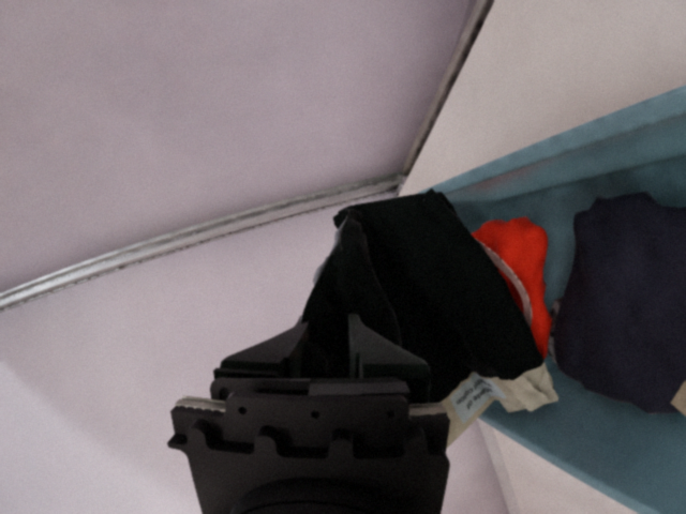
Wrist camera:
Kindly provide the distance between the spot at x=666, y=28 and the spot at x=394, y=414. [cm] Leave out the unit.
25.0

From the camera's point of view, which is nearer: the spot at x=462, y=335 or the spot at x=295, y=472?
spot at x=295, y=472

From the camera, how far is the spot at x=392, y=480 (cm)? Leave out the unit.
8.2

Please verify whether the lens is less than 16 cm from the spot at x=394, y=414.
Yes

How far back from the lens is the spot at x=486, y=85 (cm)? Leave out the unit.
28.7

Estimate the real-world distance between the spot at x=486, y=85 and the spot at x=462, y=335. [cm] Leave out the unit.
23.1

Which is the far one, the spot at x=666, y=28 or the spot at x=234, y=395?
spot at x=666, y=28

